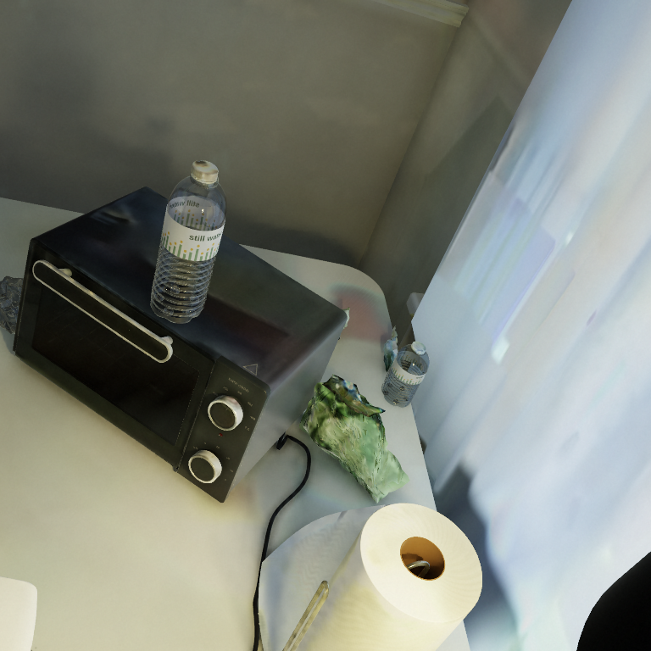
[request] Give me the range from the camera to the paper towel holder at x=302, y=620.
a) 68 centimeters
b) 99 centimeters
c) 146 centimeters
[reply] a) 68 centimeters
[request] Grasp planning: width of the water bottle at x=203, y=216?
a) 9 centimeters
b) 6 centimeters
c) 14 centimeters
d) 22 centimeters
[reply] b) 6 centimeters
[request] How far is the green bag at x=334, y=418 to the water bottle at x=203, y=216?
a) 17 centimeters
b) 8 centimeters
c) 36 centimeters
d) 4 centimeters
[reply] c) 36 centimeters
